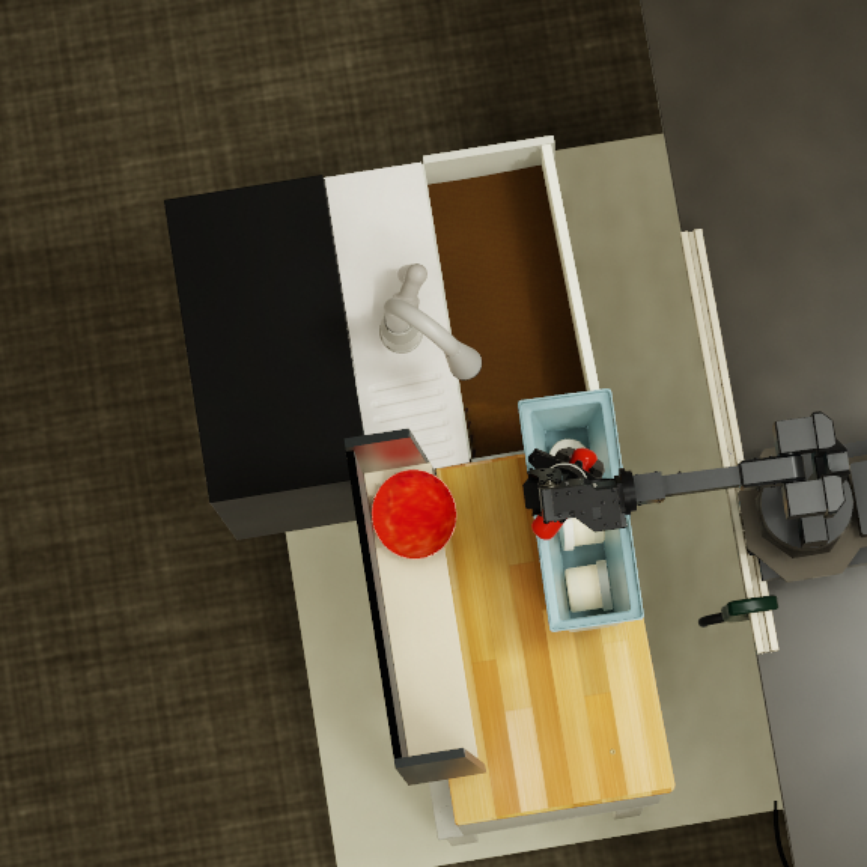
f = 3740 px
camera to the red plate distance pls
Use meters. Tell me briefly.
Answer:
It's roughly 4.10m from the lens.
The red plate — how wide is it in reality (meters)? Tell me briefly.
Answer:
Around 0.09m across.
